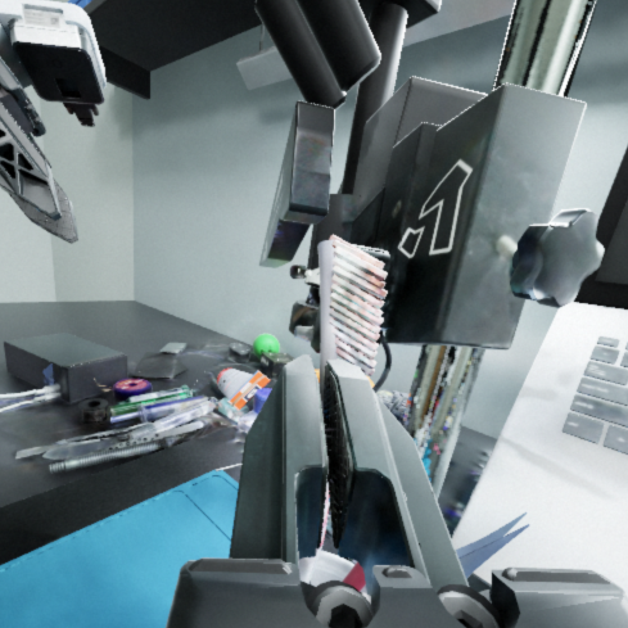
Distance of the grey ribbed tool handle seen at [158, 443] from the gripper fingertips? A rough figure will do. Roughly 29 cm
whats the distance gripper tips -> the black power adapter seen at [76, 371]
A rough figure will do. Roughly 41 cm
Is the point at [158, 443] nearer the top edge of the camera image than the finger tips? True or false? False
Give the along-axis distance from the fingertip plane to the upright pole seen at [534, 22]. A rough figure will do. Roughly 12 cm
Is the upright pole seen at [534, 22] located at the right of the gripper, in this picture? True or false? True
